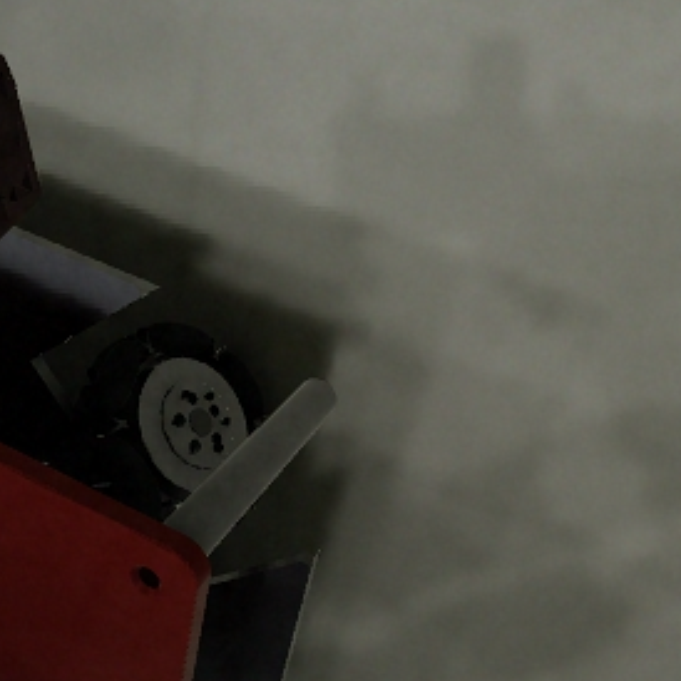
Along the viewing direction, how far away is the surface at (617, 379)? around 420 mm
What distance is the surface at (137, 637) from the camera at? around 258 mm
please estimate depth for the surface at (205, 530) around 258 mm
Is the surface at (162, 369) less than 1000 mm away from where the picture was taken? yes
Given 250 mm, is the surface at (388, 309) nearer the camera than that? no
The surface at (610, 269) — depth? around 397 mm
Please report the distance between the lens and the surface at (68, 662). around 283 mm
